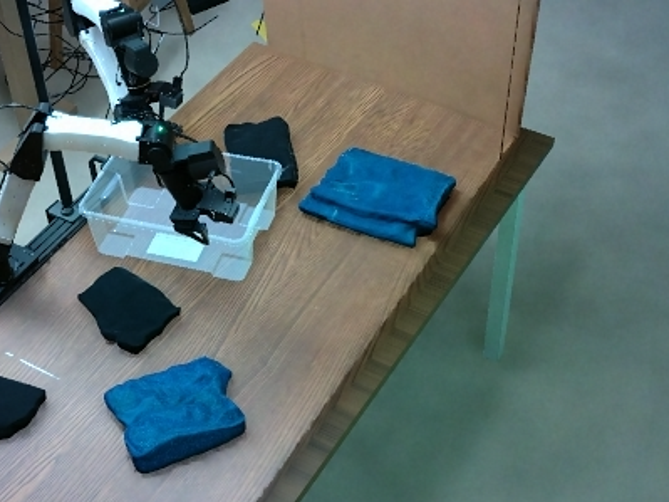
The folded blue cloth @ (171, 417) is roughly 0.21 metres across.
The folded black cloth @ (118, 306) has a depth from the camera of 2.44 metres.
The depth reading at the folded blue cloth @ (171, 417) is 2.21 metres.
